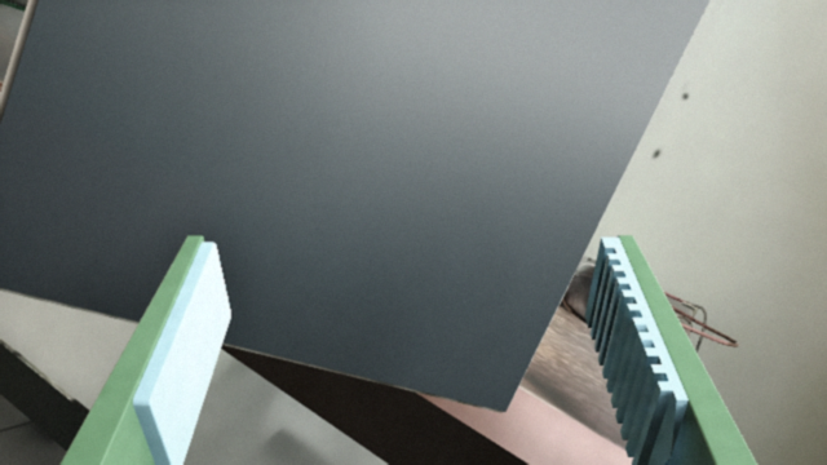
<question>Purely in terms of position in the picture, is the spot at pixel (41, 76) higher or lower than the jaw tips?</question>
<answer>In the picture, the spot at pixel (41, 76) appears higher than the jaw tips.</answer>
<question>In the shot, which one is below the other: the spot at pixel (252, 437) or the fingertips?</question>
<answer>The spot at pixel (252, 437) appears below the fingertips in the shot.</answer>
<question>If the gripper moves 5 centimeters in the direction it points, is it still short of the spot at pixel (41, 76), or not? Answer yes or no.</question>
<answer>no</answer>
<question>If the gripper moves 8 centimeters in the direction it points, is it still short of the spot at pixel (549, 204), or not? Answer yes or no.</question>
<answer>no</answer>
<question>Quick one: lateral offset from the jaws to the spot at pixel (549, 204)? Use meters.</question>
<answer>Around 0.043 meters to the right.</answer>
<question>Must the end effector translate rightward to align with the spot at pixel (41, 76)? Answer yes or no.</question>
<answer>no</answer>
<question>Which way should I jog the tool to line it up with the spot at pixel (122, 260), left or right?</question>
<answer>Going by the photo, left.</answer>
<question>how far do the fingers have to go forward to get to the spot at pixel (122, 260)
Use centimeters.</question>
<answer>Still 1.7 centimeters.</answer>
